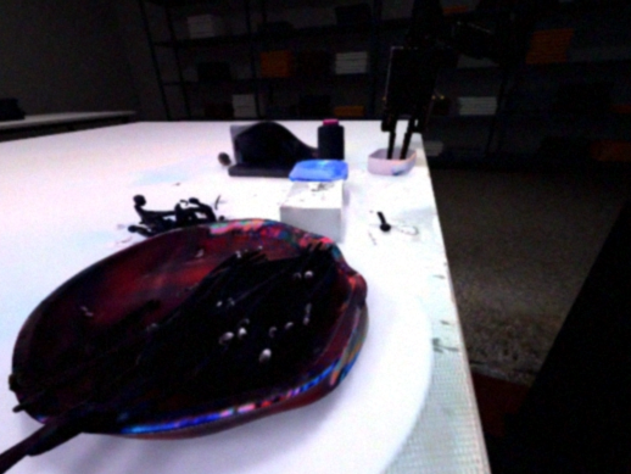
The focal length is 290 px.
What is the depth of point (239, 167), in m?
0.664
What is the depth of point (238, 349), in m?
0.178
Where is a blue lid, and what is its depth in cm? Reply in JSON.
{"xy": [330, 172], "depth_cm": 48.6}
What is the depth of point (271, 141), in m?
0.696
